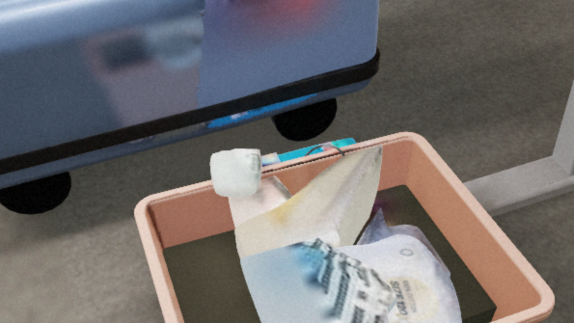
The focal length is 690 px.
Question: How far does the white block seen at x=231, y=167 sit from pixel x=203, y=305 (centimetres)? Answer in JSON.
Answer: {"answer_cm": 18.4}

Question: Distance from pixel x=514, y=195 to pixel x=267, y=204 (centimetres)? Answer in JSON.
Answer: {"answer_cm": 43.9}

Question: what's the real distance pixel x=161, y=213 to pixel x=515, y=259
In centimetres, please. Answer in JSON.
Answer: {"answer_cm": 45.7}

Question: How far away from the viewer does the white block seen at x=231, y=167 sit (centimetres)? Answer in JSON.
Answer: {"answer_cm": 92.5}

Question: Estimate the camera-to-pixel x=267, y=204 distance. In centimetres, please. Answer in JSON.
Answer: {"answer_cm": 90.5}

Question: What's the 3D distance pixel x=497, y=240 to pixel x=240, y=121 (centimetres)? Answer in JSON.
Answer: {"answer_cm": 45.3}

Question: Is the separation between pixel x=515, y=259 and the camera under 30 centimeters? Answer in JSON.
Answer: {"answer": false}

